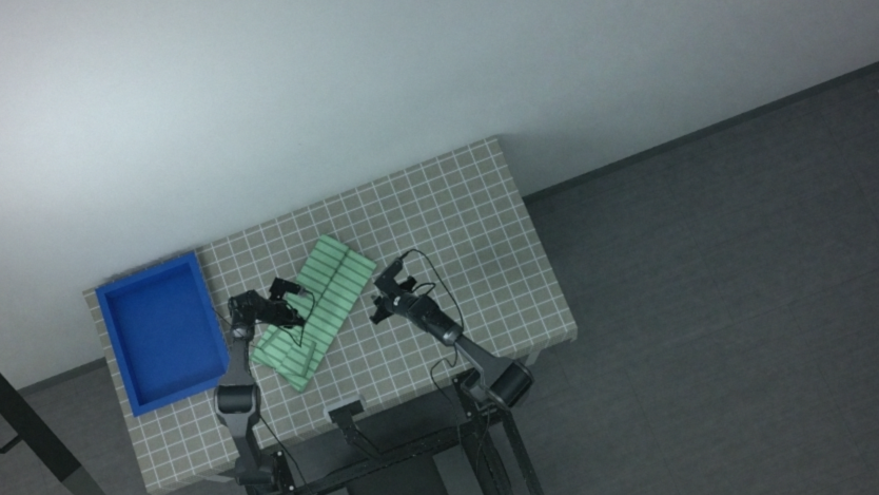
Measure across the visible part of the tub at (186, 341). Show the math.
Actual size ≈ 36.5 cm
Edges: (142, 271), (185, 397)
Size in pixels = √((185 - 142)² + (397 - 271)²) = 133 px
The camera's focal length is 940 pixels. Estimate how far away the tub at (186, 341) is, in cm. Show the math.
Depth = focal length × actual size / size in pixels = 940 × 36.5 / 133 = 258.0 cm
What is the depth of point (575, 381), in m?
3.197
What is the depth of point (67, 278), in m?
2.473
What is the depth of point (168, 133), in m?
1.944
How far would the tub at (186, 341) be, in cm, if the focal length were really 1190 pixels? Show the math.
Depth = focal length × actual size / size in pixels = 1190 × 36.5 / 133 = 326.6 cm
